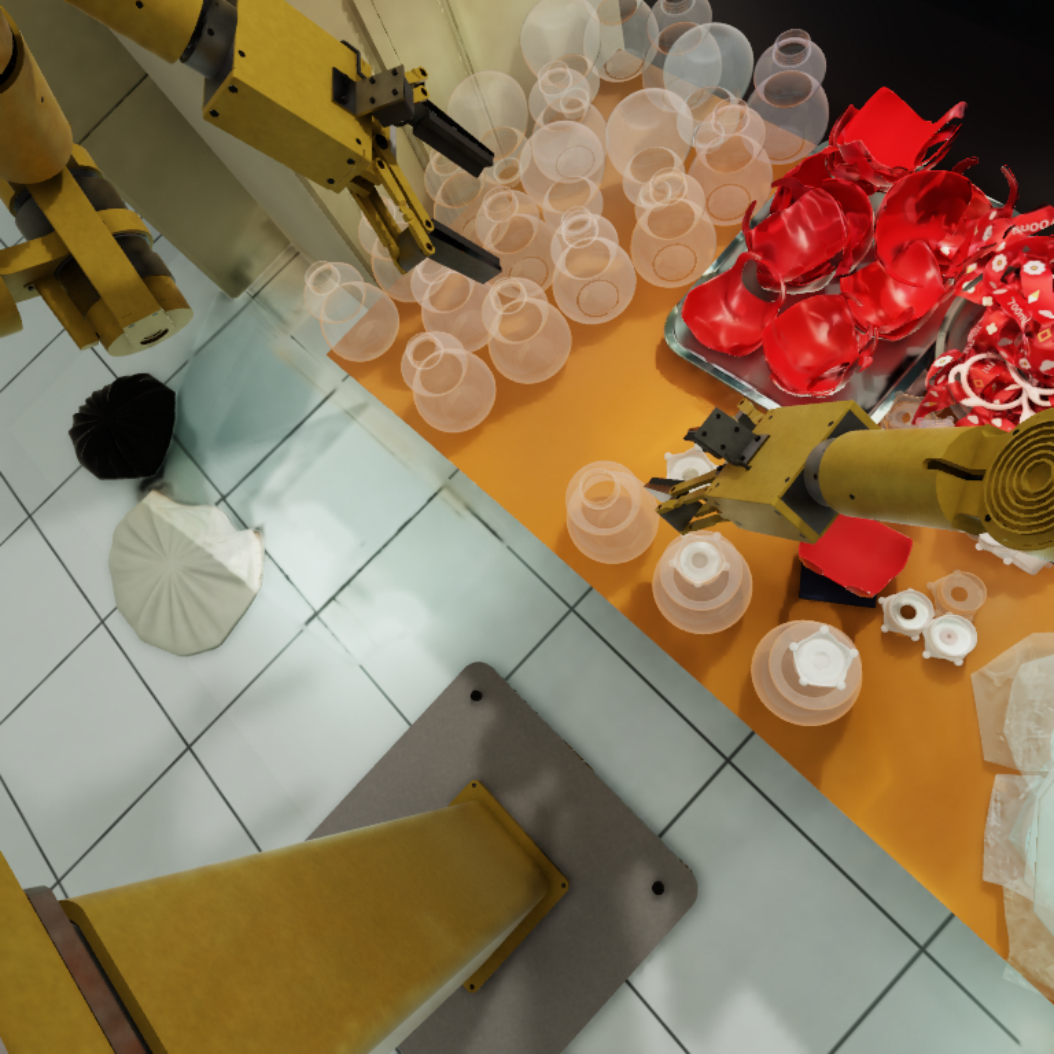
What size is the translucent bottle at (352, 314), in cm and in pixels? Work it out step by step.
Physical size ≈ 13.5 cm
Endpoints: (307, 269), (387, 349)
Size in pixels = sqrt((387 - 307)^2 + (349 - 269)^2) = 113 px
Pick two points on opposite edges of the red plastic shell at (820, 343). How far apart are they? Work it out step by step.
Physical size ≈ 9.4 cm
Endpoints: (770, 369), (854, 326)
Size in pixels = sqrt((854 - 770)^2 + (369 - 326)^2) = 94 px
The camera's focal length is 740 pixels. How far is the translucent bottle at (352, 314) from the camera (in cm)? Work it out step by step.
Distance from the camera = focal length * physical size / size in pixels = 740 * 13.5 / 113 = 88.4 cm
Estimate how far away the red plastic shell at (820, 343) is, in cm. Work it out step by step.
Distance from the camera = focal length * physical size / size in pixels = 740 * 9.4 / 94 = 74.0 cm
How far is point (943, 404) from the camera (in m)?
0.722
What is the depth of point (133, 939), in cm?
39.2
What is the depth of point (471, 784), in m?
1.054
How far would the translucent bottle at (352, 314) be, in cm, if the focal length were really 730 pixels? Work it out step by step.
Distance from the camera = focal length * physical size / size in pixels = 730 * 13.5 / 113 = 87.2 cm
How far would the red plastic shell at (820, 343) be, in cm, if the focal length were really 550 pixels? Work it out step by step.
Distance from the camera = focal length * physical size / size in pixels = 550 * 9.4 / 94 = 55.0 cm
